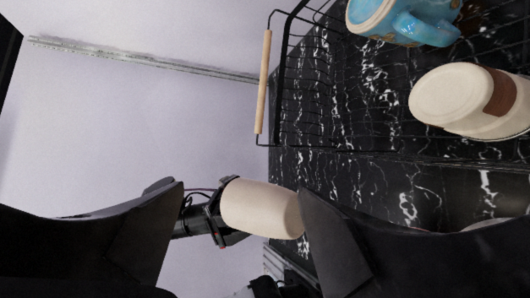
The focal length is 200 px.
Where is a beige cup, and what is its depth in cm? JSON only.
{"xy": [265, 214], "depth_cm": 23.5}
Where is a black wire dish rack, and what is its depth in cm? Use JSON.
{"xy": [265, 67], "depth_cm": 46.6}
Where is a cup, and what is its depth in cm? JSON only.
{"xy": [460, 109], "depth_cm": 19.1}
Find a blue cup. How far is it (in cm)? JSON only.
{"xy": [391, 8], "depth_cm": 24.7}
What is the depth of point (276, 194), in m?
0.242
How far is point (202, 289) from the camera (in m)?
0.743
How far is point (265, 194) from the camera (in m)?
0.249
